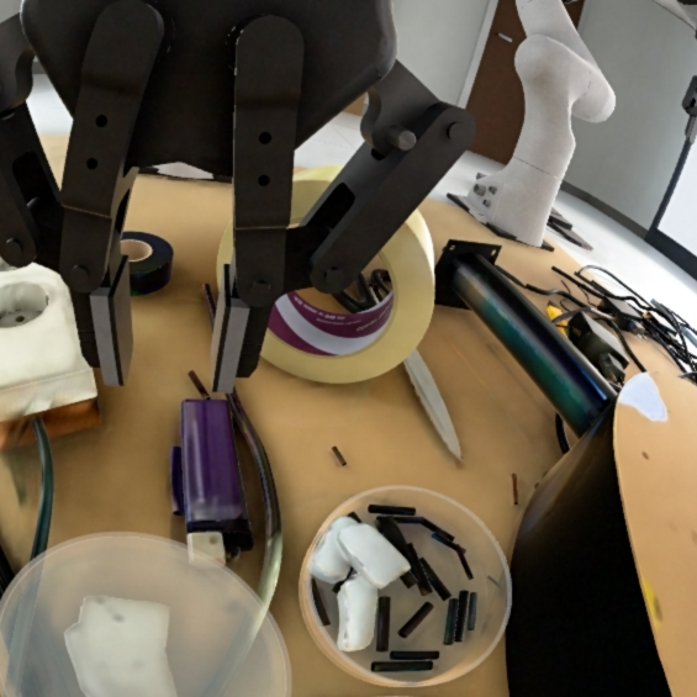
**The small white chunk near column 352, row 608 is how far from the purple lighter near column 220, row 474? (Unit: cm)**
Somewhere around 7.8 centimetres.

**The point at column 54, row 363 is how far from the small white block near column 375, row 558? (Unit: cm)**
Somewhere around 15.3 centimetres.

**The point at column 534, row 205 is how far from the point at column 376, row 272? (Unit: cm)**
Somewhere around 47.1 centimetres.

**The point at column 585, row 56 is how far from the point at column 321, row 402? (Unit: cm)**
Somewhere around 80.1 centimetres.

**The point at column 236, row 386 is how far from the point at column 310, row 323? (Unit: cm)**
Somewhere around 6.2 centimetres.

**Guess how far the small white chunk near column 352, row 608 is from the lens. (Unit: cm)**
I'd say 12.7 centimetres.

**The point at column 585, row 56 — depth? (Unit: cm)**
I'd estimate 50.1 centimetres.

